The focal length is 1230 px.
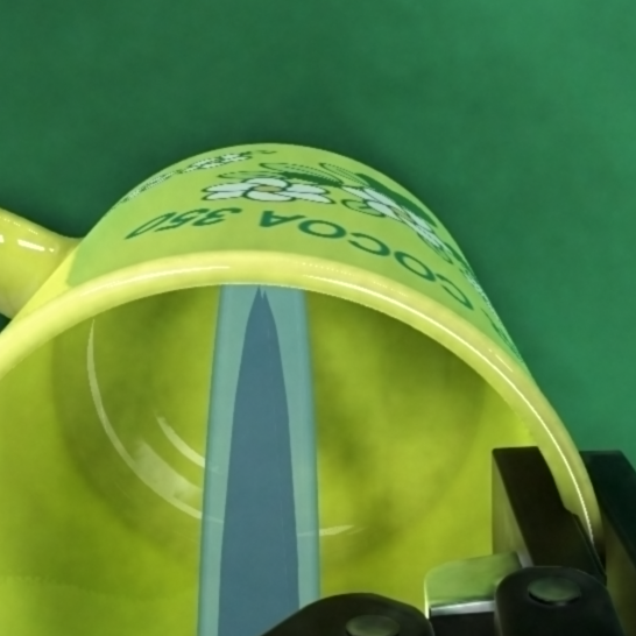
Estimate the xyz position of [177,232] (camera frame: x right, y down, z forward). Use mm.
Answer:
(-17, -11, 151)

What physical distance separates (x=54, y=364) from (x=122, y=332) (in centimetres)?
1.4

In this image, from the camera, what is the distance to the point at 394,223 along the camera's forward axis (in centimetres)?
17.7

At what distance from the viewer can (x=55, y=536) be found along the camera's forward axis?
207 mm

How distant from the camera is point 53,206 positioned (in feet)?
0.80

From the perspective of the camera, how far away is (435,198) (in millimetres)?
244

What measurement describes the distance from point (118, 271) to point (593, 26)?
0.14 m

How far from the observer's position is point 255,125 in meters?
0.24

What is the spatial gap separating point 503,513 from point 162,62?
12.2cm

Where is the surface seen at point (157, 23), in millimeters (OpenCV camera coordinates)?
(-31, -56, 232)

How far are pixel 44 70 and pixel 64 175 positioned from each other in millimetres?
21

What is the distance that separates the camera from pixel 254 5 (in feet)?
0.76

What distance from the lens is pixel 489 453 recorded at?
0.22m

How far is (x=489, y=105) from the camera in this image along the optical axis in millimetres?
239

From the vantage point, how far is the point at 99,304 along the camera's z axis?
135mm

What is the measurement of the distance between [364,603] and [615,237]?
0.14 meters

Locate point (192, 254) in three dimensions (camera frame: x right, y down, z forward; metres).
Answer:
(-0.014, -0.007, 0.135)
